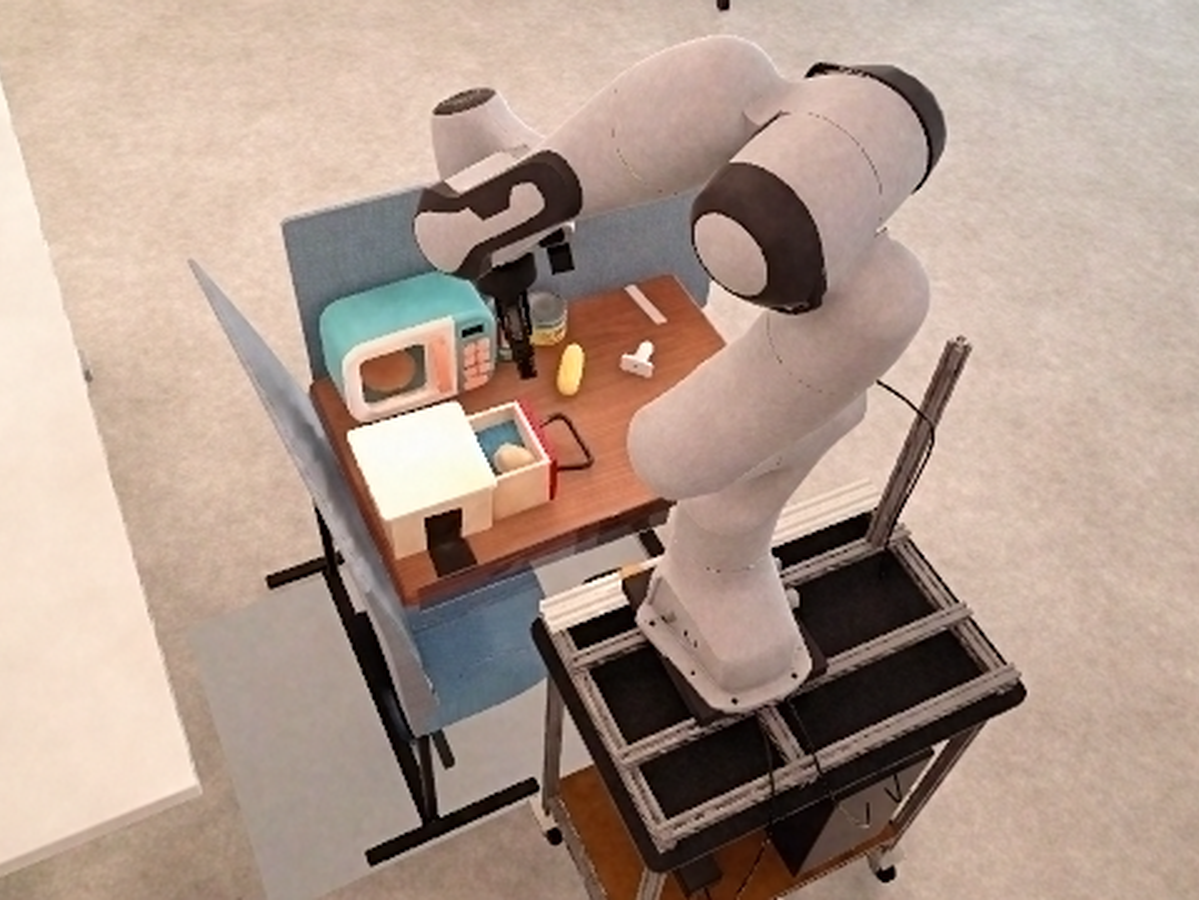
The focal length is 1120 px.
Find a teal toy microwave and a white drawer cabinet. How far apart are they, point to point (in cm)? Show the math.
Teal toy microwave: pixel (418, 338), depth ≈ 146.6 cm
White drawer cabinet: pixel (430, 471), depth ≈ 137.8 cm
Difference across the image ≈ 17.5 cm
Depth difference = 146.6 - 137.8 = 8.8 cm
Straight-line distance = √(difference across the image² + depth difference²) = √(17.5² + 8.8²) = 19.6 cm
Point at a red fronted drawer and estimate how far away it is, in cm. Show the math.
Pixel: (540, 478)
Opposite edges: (515, 402), (548, 502)
Apparent size = √((548 - 515)² + (502 - 402)²) = 105 px
Actual size ≈ 13.8 cm
Distance = focal length × actual size / apparent size = 1120 × 13.8 / 105 = 147.2 cm
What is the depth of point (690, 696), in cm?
126.9
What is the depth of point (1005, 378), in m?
2.579
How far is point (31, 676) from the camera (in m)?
1.226
